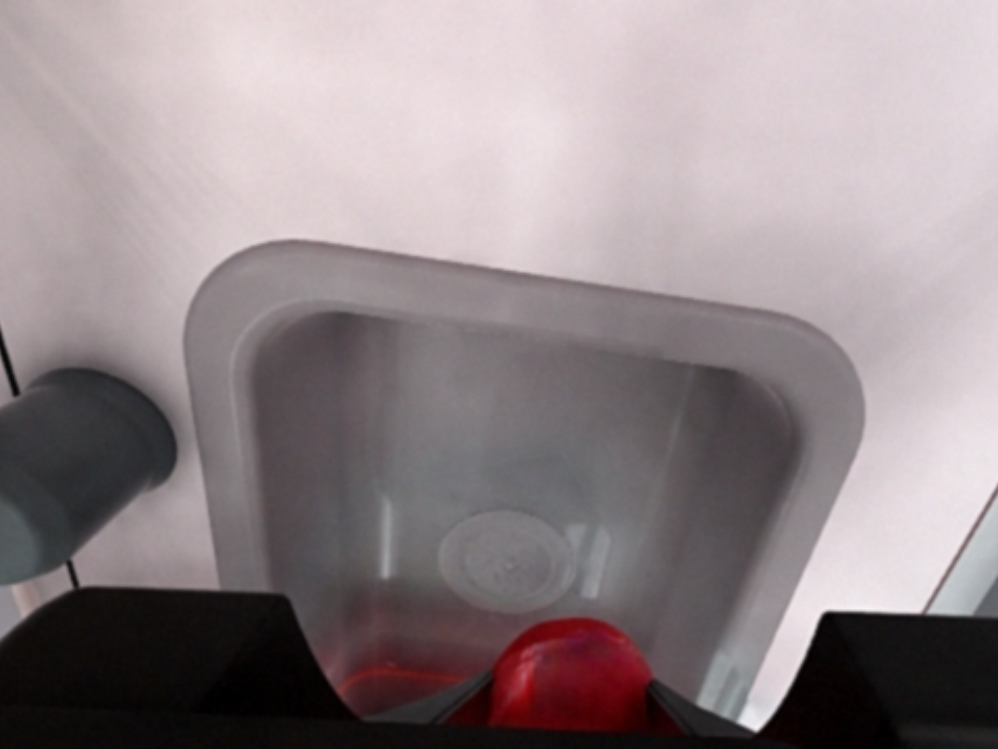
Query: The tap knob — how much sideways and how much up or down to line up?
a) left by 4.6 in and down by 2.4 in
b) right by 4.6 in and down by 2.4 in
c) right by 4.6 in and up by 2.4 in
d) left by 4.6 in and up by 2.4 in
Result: d
